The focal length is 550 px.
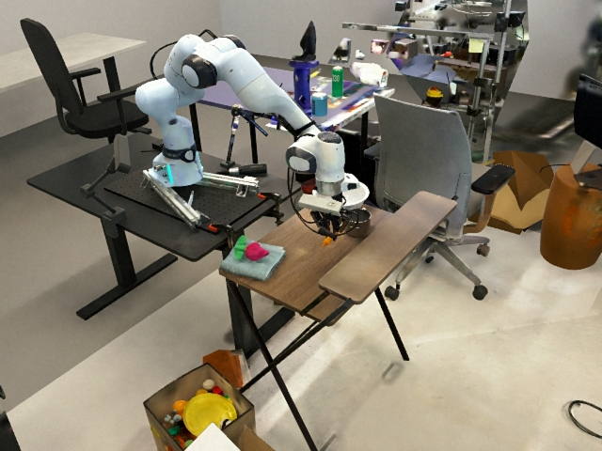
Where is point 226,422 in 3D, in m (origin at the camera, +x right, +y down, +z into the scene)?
(-0.252, 0.665, 1.865)

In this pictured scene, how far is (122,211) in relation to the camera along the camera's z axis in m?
1.990

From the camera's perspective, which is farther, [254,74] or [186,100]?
[186,100]

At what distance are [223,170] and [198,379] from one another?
0.832m

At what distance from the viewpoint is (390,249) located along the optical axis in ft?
5.365

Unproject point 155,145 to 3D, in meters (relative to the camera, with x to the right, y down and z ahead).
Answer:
(-0.656, -0.363, 2.493)

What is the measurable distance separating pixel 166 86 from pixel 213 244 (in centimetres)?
56.1

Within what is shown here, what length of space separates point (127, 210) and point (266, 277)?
678mm

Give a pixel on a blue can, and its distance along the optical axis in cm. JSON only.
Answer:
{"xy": [319, 97], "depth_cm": 256.3}

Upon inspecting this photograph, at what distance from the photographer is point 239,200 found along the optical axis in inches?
81.81

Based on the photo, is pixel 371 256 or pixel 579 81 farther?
pixel 579 81

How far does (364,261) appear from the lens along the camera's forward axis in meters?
1.588

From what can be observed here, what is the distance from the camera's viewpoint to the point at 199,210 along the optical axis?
202.3 centimetres

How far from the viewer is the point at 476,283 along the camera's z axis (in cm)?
265.9

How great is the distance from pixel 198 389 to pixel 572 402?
1444mm

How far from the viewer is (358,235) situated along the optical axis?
1.911 m

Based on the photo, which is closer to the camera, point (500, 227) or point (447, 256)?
point (447, 256)

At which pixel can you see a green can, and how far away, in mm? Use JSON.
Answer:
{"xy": [340, 87], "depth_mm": 2901}

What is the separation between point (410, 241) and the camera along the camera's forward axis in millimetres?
1670
